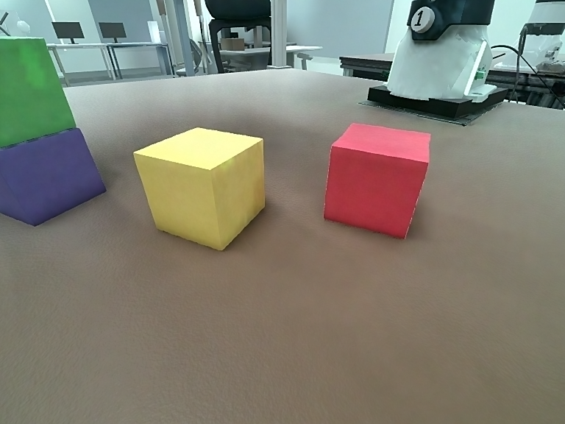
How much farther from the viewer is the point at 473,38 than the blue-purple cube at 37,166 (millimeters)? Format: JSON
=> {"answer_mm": 216}
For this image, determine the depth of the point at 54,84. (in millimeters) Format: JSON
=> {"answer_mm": 196}
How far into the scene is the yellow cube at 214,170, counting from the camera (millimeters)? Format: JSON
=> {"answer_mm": 151}
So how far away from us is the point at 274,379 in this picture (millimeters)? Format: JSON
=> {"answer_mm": 115}
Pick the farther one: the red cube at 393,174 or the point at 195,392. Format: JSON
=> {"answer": "red cube at 393,174"}
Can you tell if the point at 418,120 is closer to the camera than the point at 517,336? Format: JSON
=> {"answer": false}
